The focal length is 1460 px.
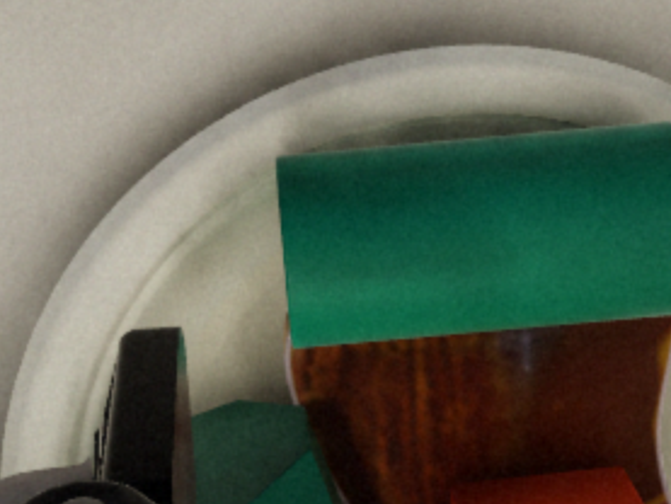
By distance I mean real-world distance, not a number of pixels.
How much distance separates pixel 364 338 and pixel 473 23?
0.06m

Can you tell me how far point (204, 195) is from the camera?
8.84 inches

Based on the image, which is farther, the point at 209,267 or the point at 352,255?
the point at 209,267

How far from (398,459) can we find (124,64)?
7.9 cm

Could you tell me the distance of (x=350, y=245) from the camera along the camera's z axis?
0.680 ft

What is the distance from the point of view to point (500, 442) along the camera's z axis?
0.24 m

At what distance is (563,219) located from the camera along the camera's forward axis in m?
0.21

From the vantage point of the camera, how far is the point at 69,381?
0.23 m

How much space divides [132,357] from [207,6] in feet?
0.32

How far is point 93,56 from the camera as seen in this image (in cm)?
23.4

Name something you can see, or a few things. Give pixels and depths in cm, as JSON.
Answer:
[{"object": "green cylinder", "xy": [388, 212], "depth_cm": 20.8}]

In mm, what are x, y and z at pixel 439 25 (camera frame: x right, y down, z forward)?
(17, -37, 238)

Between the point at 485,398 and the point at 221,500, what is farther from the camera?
the point at 485,398

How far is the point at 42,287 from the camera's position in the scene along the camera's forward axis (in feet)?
0.80

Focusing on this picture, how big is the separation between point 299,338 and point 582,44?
2.78 inches

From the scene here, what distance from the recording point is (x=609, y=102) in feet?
0.74

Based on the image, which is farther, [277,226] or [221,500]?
[277,226]

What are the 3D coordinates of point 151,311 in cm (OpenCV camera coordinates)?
(-3.0, 1.0, 23.5)
